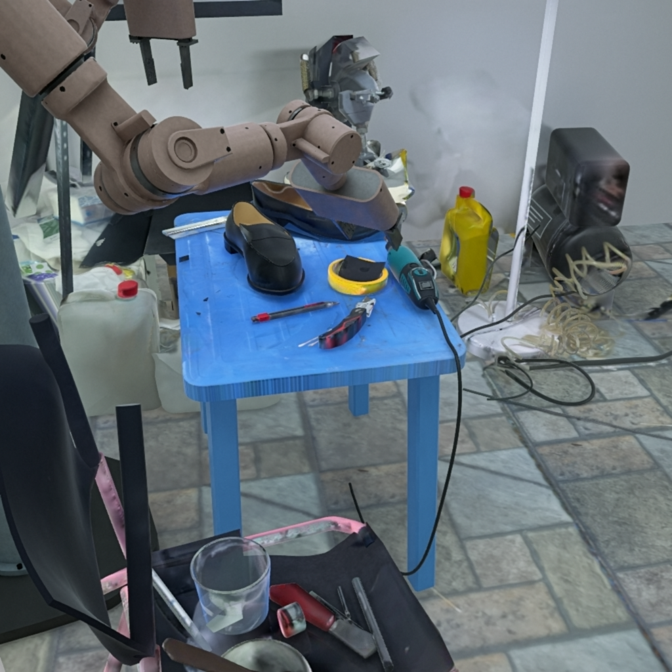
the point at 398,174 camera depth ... 6.1 feet
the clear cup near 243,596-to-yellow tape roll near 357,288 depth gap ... 1.2 feet
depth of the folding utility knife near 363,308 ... 3.9 feet
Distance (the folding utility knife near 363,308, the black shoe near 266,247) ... 0.7 feet
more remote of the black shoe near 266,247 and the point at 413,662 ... The black shoe near 266,247
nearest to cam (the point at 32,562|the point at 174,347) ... The point at 32,562
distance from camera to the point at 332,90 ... 6.3 feet
